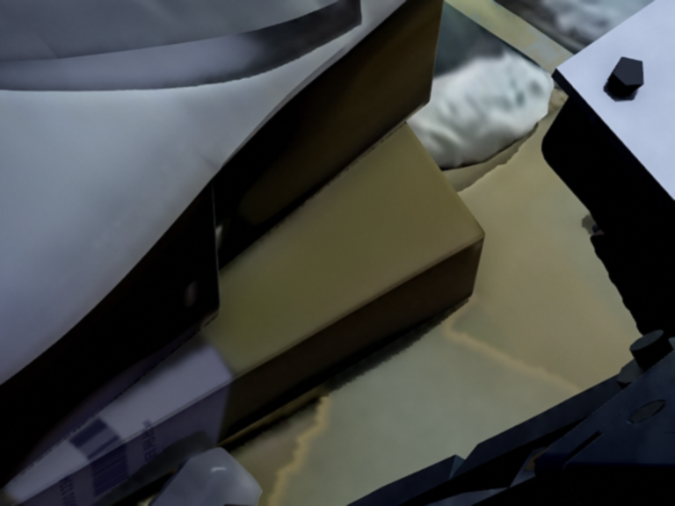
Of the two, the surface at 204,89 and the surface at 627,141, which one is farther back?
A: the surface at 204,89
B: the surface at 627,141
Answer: A
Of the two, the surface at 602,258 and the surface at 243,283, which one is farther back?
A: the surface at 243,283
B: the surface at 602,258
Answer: A
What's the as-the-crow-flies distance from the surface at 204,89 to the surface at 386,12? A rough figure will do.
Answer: 2 inches
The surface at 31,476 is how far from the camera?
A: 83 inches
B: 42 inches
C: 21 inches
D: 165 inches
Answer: C
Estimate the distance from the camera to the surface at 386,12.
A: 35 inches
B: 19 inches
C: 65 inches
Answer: B
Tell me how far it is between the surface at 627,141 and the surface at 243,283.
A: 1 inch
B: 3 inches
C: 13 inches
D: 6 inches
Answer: C
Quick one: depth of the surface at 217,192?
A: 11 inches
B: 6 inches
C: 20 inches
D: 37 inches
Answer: C
